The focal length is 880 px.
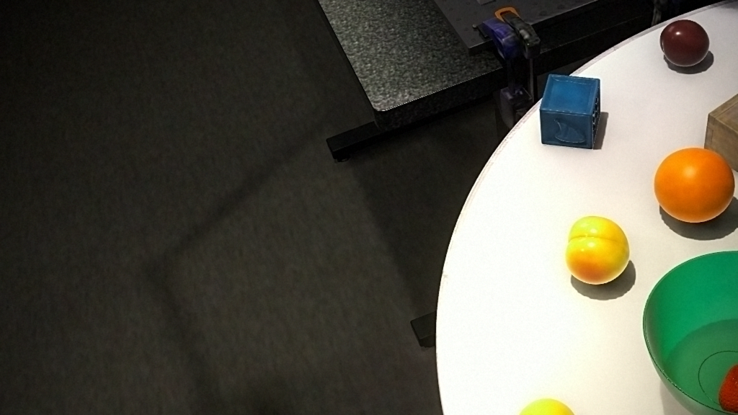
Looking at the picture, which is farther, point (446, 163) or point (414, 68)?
point (446, 163)

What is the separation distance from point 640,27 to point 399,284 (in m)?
1.131

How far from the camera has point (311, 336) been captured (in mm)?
2143

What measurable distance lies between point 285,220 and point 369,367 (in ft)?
1.758

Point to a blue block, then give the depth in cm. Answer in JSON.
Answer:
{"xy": [563, 108], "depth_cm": 92.0}

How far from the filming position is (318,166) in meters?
2.507

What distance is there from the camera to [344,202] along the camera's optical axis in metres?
2.400

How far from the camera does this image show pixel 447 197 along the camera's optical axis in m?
2.338

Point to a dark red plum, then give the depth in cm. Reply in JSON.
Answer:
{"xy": [692, 37], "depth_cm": 95.9}

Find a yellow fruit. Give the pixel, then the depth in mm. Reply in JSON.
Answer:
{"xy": [592, 253], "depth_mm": 793}

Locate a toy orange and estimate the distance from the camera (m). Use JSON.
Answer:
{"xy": [682, 188], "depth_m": 0.812}

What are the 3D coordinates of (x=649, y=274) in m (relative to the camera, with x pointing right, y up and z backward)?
(0.264, -0.063, -0.829)

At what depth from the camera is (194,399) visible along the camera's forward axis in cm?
209.3

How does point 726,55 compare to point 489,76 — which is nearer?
point 726,55

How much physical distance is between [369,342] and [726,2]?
126.5 centimetres

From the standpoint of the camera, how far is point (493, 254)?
879 millimetres

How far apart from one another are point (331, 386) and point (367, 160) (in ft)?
2.323

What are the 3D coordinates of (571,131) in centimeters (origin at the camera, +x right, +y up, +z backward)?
(21.3, 8.0, -93.1)

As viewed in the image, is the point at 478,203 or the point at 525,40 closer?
the point at 478,203

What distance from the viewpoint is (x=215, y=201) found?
2.498 metres

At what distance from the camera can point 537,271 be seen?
2.807 feet
